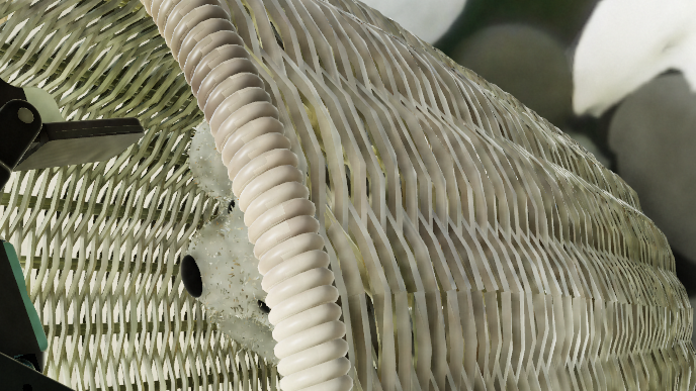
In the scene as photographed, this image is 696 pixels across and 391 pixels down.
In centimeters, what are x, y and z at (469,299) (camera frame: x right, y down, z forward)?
(2.6, 2.2, 20.9)

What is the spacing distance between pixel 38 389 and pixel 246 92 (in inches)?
4.10

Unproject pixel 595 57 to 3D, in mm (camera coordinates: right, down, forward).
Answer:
(108, -60, 433)

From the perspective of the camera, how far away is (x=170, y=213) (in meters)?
0.442

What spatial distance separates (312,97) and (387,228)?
3.0 centimetres

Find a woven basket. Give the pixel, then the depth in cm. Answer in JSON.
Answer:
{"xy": [504, 273], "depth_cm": 23.0}

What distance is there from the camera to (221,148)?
0.584 feet

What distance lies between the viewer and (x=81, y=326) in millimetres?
430

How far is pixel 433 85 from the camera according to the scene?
252mm

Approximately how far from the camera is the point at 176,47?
0.183 meters

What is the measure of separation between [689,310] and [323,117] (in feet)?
0.789

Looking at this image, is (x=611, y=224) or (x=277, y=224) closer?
(x=277, y=224)

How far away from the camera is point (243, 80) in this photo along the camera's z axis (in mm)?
177

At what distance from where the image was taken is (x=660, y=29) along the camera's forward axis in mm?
418

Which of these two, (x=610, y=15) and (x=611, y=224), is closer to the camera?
(x=611, y=224)

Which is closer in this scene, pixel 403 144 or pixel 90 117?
pixel 403 144

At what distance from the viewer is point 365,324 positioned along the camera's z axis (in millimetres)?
180

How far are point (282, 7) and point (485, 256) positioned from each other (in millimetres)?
71
